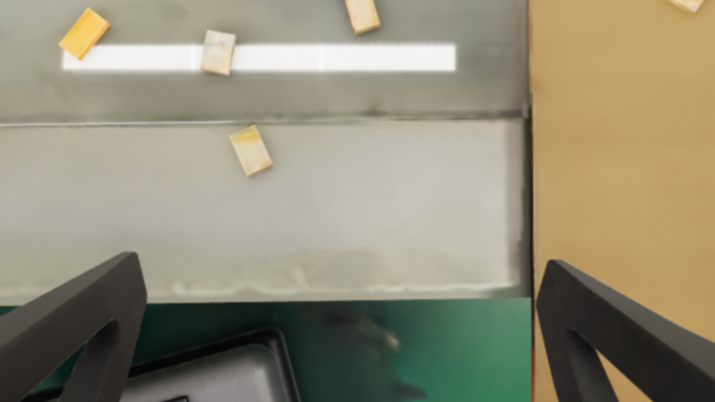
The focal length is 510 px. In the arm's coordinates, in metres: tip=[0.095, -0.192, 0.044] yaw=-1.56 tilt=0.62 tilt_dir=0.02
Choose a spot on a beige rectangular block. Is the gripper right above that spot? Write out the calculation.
Beige rectangular block: at (254, 147)
Going straight down, the gripper lands at: (341, 246)
Gap right in the image ≈ -0.039 m
Gap up in the image ≈ 0.042 m
Image right, in the arm's axes = (cos(yaw), sin(yaw)) = (cos(-1.56), sin(-1.56)) = (0.011, -1.000)
Image up, in the arm's axes = (-sin(yaw), cos(yaw)) = (1.000, 0.011)
Move = gap right × image right + gap up × image up = -0.039 × (0.011, -1.000) + 0.042 × (1.000, 0.011) = (0.042, 0.039) m
New position = tip + move = (0.095, -0.192) + (0.042, 0.039) = (0.137, -0.153) m
Distance to move = √(0.042² + 0.039²) = 0.057 m
Lined up (within 0.02 m)? 0.057 ≥ 0.02, so no
